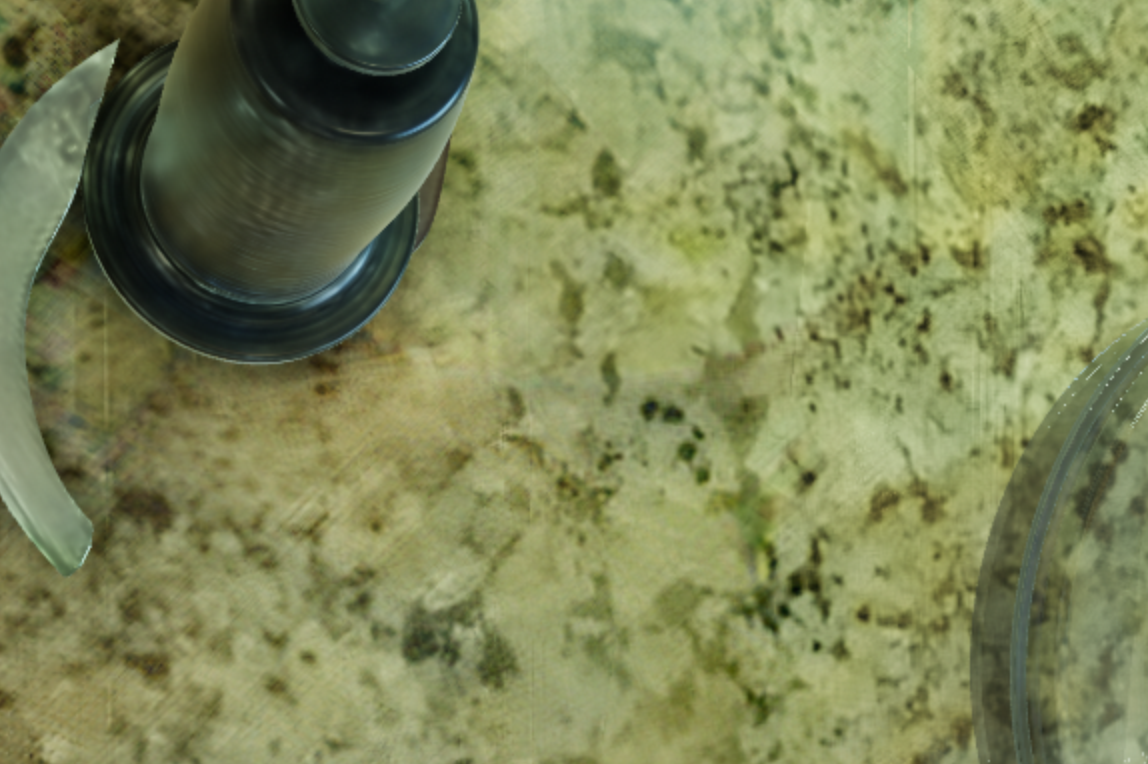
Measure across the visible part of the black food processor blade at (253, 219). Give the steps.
Physical size ~ 7.0 cm
Opposite edges: (106, 46), (351, 334)
Size in the image = sqrt((351 - 106)**2 + (334 - 46)**2) = 378 px
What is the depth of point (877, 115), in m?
0.380
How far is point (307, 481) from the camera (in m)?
0.340
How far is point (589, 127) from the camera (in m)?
0.358
